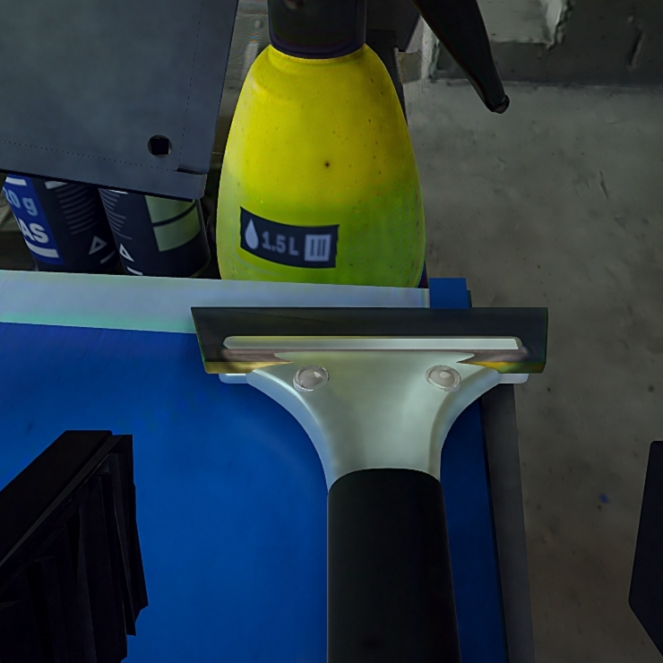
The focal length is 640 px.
Let me check the distance from the surface at (252, 216) to the surface at (42, 70). I need it in centimetres. Answer: 25.5 cm
The surface at (350, 471) is how far from the camera, in centimetres? Answer: 14.4 cm
Which one is more distant from the lens: the surface at (360, 371) or the surface at (427, 623)? Answer: the surface at (360, 371)
which one closer to camera, the surface at (7, 547) or the surface at (42, 70)? Answer: the surface at (7, 547)
I want to know how far the surface at (82, 655) is from the camera. I need it in centimetres. Answer: 7.1 cm
In this picture, how far from the camera is the surface at (252, 216), in centimetres? Answer: 36.5 cm
Now find how far the surface at (82, 655) is from the surface at (7, 547). I need it in centimetres. Answer: 1.8 cm
